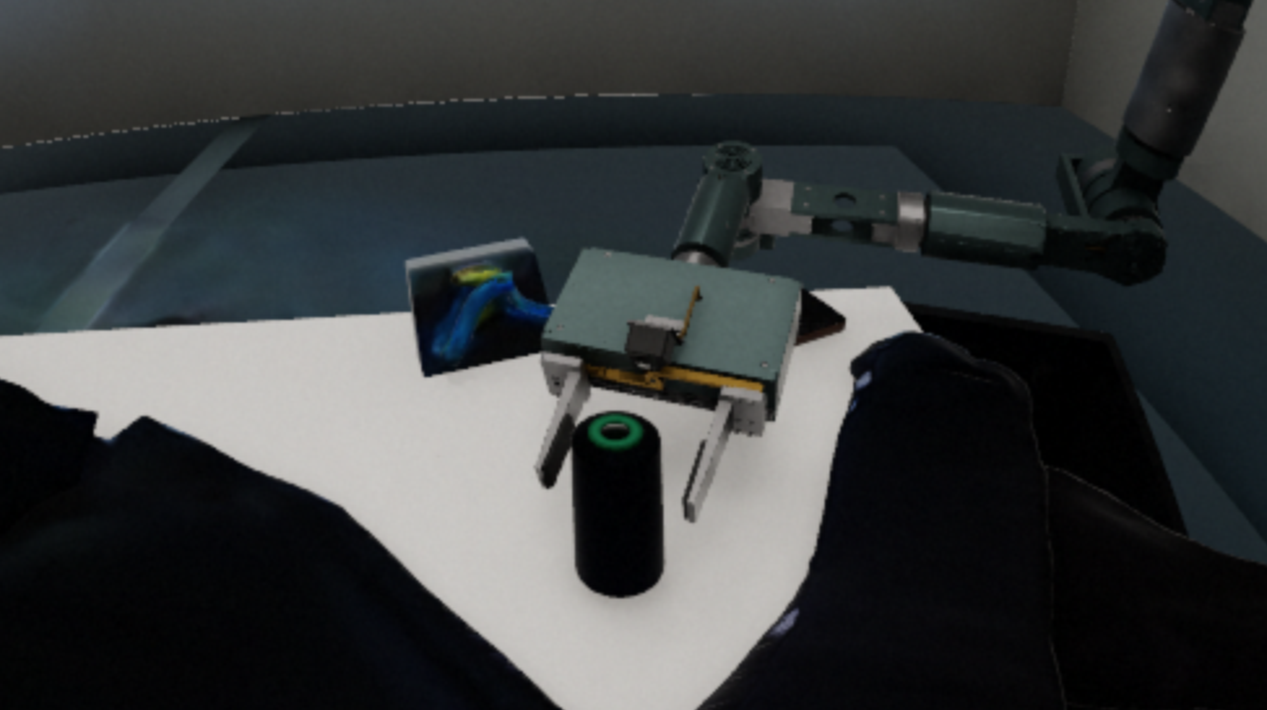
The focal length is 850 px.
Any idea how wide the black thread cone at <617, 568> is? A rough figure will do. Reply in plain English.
5 centimeters, roughly.
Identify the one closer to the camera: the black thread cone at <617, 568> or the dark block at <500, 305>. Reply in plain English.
The nearer one is the black thread cone.
